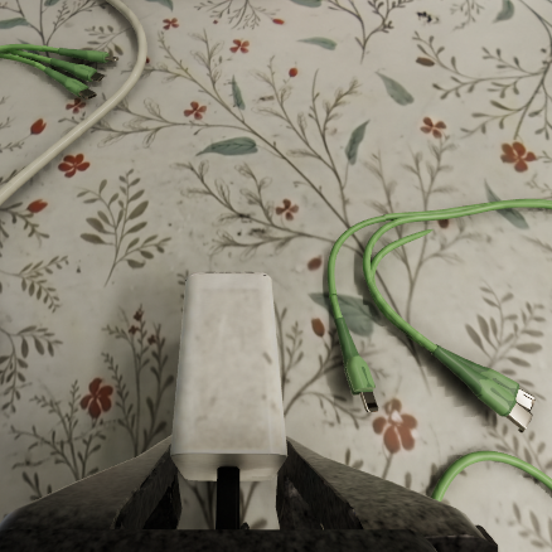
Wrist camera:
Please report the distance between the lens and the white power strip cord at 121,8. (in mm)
232 millimetres
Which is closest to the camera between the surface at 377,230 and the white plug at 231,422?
the white plug at 231,422
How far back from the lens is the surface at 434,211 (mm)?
206 millimetres
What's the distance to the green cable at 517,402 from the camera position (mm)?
168 millimetres
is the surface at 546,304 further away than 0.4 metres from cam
no
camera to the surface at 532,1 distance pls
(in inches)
10.7 inches
